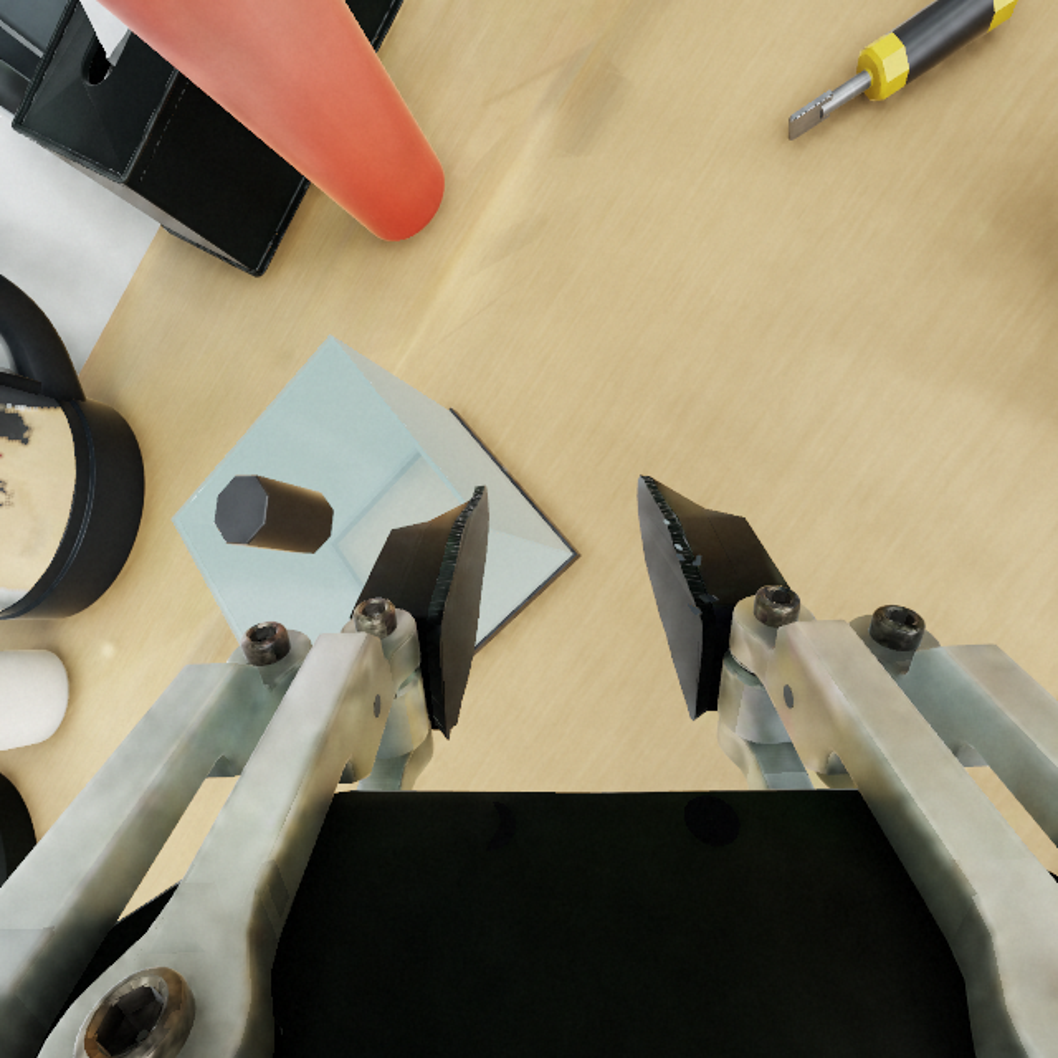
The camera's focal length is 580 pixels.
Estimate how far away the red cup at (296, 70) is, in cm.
23.9
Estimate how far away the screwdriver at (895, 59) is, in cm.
22.6
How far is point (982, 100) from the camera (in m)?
0.233
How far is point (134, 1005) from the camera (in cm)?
3.2
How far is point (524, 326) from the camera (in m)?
0.298
